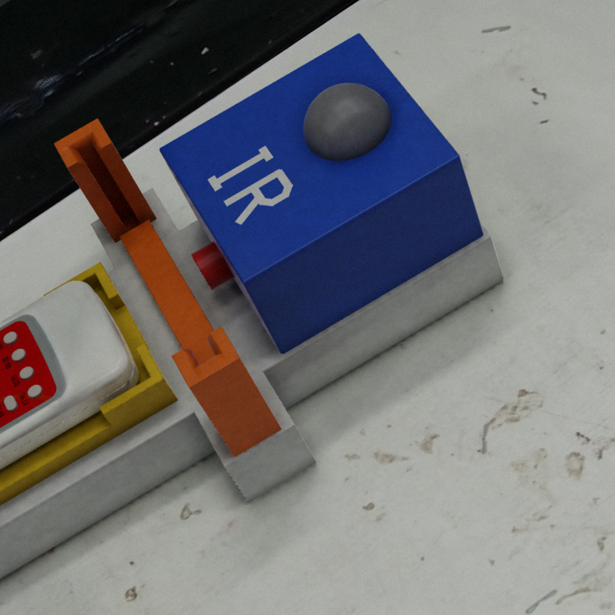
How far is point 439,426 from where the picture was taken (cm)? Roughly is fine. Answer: 57
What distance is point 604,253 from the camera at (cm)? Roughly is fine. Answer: 60
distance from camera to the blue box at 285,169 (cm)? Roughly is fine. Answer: 56
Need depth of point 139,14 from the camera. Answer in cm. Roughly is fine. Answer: 75
